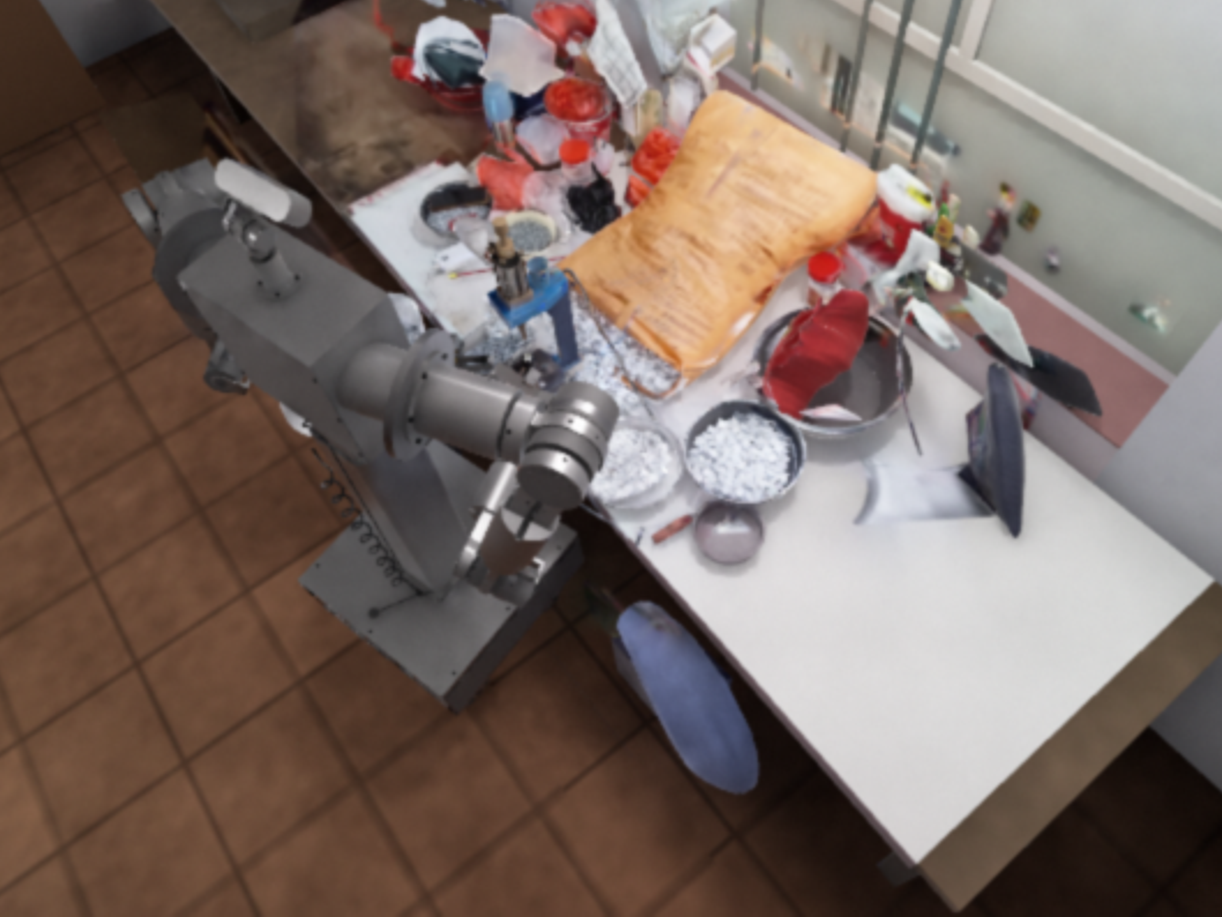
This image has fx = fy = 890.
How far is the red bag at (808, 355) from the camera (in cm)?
191.5
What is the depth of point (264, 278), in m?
1.370
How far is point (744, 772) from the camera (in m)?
2.192
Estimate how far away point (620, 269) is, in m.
2.318
